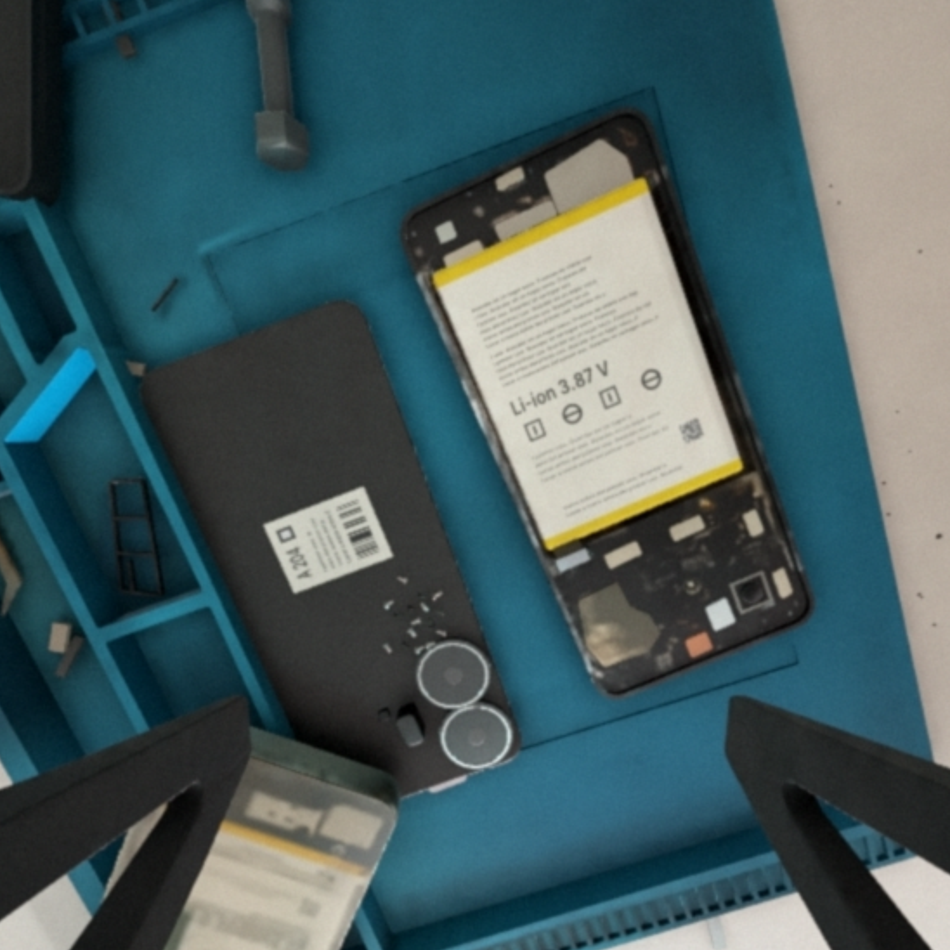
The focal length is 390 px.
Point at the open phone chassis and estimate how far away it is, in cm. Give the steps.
Location: (671, 604)
Edges: (515, 157), (719, 658)
Size in pixels = sqrt((719 - 515)^2 + (658 - 157)^2) = 541 px
Physical size: about 16.5 cm
Distance from the camera = focal length * physical size / size in pixels = 390 * 16.5 / 541 = 11.9 cm
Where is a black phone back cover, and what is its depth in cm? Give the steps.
Location: (330, 489)
Edges: (244, 334), (418, 791)
Size in pixels = sqrt((418 - 244)^2 + (791 - 334)^2) = 489 px
Physical size: about 16.1 cm
Distance from the camera = focal length * physical size / size in pixels = 390 * 16.1 / 489 = 12.8 cm
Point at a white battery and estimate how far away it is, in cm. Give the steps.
Location: (595, 307)
Edges: (536, 225), (655, 506)
Size in pixels = sqrt((655 - 536)^2 + (506 - 225)^2) = 305 px
Physical size: about 8.9 cm
Distance from the camera = focal length * physical size / size in pixels = 390 * 8.9 / 305 = 11.4 cm
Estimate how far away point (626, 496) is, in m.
0.12
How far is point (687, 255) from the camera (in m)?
0.11
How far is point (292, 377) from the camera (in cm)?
11.9
